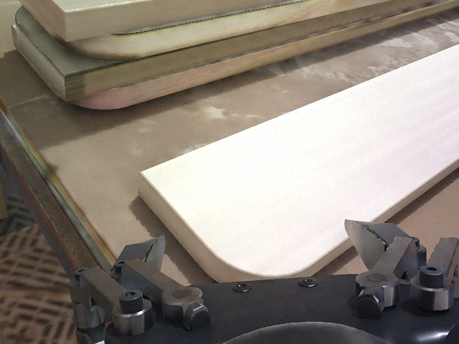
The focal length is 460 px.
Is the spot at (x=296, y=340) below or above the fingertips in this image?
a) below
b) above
a
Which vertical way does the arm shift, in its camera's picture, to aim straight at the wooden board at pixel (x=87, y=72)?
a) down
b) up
b
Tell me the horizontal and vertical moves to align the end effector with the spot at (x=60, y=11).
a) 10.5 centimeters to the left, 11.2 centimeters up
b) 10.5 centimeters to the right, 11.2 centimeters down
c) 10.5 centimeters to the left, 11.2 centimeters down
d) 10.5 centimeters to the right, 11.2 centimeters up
a
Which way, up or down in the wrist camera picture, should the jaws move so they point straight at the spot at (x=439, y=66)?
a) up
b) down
a
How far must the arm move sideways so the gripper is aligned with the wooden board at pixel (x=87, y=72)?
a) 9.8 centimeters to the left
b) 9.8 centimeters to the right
a
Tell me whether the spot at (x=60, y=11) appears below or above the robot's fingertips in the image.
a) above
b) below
a
